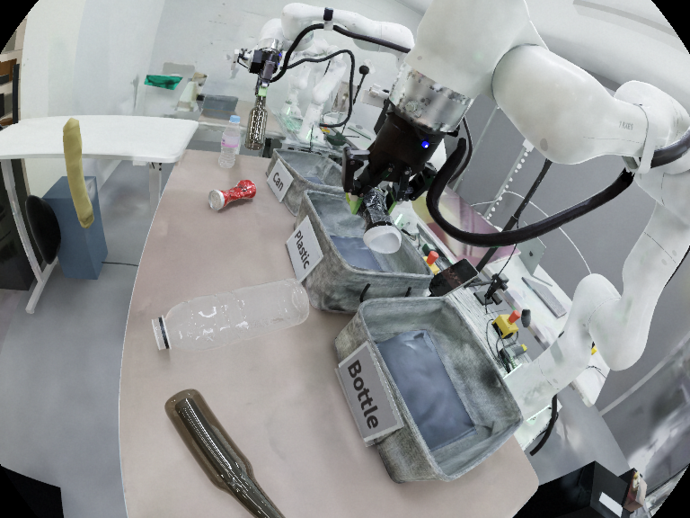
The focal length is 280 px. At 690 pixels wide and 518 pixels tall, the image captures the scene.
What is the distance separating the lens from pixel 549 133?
0.16 m

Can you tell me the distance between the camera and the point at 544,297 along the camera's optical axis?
110.2cm

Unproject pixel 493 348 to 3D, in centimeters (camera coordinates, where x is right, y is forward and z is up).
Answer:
(49.3, 79.3, -29.6)

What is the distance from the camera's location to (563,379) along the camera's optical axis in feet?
1.46

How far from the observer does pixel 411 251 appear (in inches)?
23.53

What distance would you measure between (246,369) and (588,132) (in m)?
0.47

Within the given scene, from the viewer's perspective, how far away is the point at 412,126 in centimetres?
26.4

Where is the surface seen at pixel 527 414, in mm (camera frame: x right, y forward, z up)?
(462, 514, -391)

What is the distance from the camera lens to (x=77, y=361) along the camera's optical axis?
0.79 m

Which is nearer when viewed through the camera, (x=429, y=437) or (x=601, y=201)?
(x=601, y=201)

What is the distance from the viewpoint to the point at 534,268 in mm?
1244

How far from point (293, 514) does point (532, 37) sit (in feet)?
1.88

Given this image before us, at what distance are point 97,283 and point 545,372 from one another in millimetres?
1997

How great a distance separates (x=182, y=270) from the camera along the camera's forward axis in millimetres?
438

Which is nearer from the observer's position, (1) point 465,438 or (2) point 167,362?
(2) point 167,362

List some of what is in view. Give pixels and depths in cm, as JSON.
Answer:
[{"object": "clear plastic bottle", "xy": [221, 318], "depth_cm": 32.1}, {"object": "bottle sign", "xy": [355, 375], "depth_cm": 35.9}, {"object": "emergency stop button", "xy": [507, 330], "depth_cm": 82.1}, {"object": "gray fabric basket", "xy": [424, 335], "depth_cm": 52.2}, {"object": "black crushed can", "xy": [389, 236], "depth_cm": 36.3}]

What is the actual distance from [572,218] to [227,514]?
52.3 cm

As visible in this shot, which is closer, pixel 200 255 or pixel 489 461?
pixel 489 461
